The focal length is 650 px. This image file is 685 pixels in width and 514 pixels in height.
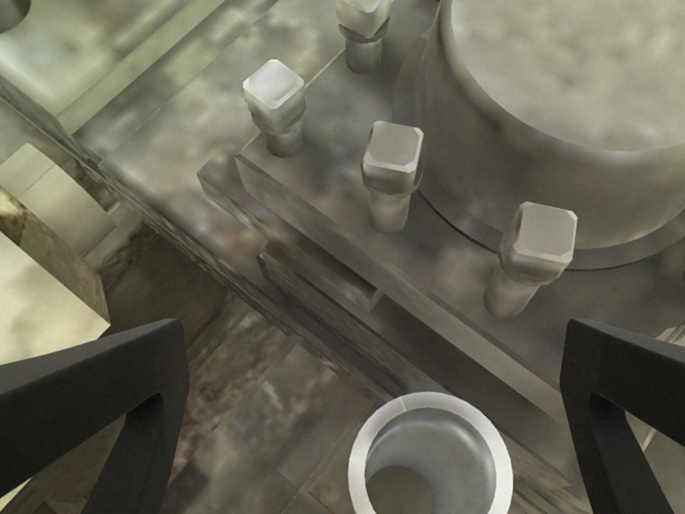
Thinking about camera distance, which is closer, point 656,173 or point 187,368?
point 187,368

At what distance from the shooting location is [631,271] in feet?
0.624

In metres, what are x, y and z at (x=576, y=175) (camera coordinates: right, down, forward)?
(0.059, -0.020, 0.161)

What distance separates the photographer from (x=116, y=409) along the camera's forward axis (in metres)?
0.087

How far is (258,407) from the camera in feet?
1.227

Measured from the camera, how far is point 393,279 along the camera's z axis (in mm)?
199

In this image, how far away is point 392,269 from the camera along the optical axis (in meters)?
0.194

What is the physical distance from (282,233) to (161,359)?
0.149 metres

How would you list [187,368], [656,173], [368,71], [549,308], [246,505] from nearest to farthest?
1. [187,368]
2. [656,173]
3. [549,308]
4. [368,71]
5. [246,505]

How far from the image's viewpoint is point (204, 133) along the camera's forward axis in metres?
0.377

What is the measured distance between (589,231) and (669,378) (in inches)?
4.38

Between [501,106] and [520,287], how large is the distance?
45 millimetres

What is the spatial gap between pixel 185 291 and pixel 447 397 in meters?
0.399

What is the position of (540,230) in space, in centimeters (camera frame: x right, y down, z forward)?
(4.4, -0.6, 14.4)

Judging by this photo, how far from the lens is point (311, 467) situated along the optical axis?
360 mm

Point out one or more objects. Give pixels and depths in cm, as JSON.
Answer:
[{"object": "tube", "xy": [453, 425], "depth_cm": 19.3}]

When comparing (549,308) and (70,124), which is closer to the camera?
(549,308)

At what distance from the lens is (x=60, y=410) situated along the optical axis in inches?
2.86
